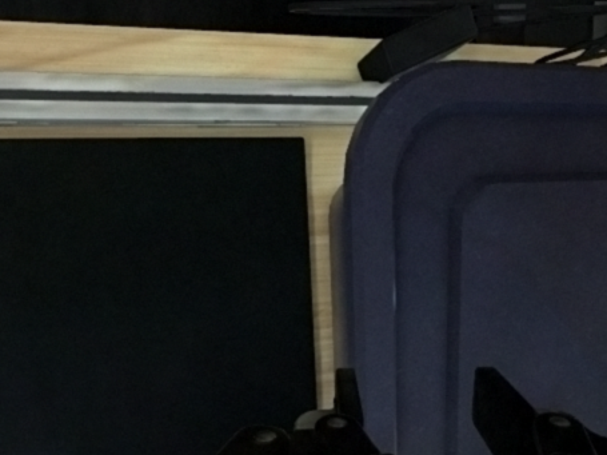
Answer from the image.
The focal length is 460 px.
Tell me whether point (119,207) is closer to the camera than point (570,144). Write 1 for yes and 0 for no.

0

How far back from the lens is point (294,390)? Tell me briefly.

Looks like 485 millimeters.

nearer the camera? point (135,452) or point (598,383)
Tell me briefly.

Point (598,383), by the look of it.

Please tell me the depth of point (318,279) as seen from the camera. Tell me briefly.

507 millimeters or so.

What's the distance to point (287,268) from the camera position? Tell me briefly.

About 482 millimeters from the camera.

